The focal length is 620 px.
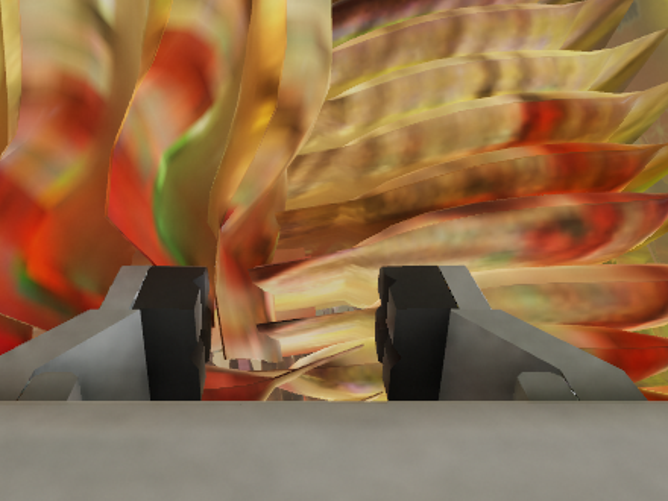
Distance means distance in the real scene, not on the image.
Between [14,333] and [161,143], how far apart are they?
69mm

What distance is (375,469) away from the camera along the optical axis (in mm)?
52

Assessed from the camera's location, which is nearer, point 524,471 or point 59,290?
point 524,471

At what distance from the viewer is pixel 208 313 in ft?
0.361

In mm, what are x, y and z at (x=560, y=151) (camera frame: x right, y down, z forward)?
(55, -24, 154)

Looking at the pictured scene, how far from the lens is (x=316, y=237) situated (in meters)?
0.181

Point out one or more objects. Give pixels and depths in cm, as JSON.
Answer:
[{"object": "snack", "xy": [286, 114], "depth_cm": 9.8}]

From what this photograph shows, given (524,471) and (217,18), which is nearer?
(524,471)

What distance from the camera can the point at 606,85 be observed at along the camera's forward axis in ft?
0.636

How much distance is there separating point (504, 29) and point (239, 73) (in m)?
0.096

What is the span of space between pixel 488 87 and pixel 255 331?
0.090m

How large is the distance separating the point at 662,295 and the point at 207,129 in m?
0.102

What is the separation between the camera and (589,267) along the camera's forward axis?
14.4 centimetres

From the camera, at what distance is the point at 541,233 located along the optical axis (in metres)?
0.149

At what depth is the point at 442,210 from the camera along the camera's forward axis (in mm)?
154

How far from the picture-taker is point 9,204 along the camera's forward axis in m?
0.090

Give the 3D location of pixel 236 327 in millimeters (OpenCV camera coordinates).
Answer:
(-20, 15, 122)
